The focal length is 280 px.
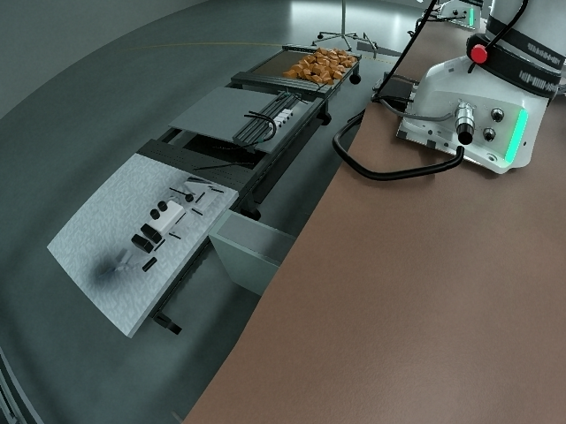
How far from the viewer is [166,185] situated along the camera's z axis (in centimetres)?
105.6

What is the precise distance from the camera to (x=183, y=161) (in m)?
1.135

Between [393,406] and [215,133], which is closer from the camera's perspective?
[393,406]

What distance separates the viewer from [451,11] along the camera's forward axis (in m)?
0.832

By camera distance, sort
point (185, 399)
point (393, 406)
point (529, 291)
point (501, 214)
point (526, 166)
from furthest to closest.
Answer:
point (185, 399)
point (526, 166)
point (501, 214)
point (529, 291)
point (393, 406)

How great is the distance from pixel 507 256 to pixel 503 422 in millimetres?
168

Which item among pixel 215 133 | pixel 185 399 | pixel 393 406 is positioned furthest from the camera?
pixel 215 133

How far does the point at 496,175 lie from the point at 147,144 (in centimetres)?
138.6

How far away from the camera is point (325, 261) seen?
245mm

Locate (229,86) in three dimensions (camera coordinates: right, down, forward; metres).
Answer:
(-0.345, -0.812, 1.652)

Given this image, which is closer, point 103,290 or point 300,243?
point 300,243

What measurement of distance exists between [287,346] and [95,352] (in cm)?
112.7

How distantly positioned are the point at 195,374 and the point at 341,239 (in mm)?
868

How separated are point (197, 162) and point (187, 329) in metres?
0.673

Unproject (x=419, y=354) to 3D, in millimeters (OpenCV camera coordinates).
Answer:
(109, 114, 184)

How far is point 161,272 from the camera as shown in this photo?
811mm

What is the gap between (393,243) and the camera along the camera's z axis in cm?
25.1

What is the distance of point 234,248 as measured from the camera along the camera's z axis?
0.767m

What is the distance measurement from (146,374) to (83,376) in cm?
32.0

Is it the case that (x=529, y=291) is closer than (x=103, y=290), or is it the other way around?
(x=529, y=291)

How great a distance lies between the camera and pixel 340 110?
1.759 meters

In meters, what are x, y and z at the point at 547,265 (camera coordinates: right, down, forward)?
(0.298, 0.060, 0.210)

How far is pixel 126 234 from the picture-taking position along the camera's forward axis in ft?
2.997
